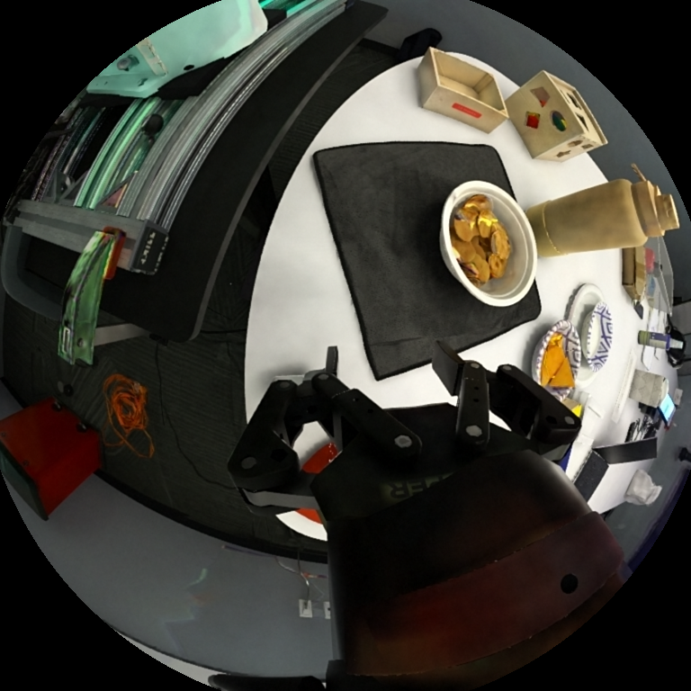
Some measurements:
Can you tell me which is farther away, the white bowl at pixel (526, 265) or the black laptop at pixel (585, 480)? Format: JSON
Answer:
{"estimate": "black laptop"}
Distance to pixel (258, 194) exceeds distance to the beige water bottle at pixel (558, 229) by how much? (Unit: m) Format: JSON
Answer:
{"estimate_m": 0.228}
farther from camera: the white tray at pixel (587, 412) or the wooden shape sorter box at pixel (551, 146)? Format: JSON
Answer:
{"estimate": "white tray"}
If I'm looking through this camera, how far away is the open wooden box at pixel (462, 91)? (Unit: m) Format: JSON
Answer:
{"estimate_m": 0.258}
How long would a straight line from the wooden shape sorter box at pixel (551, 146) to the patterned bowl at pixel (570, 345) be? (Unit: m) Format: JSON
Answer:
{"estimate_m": 0.376}
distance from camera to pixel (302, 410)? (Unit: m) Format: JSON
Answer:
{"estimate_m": 0.115}
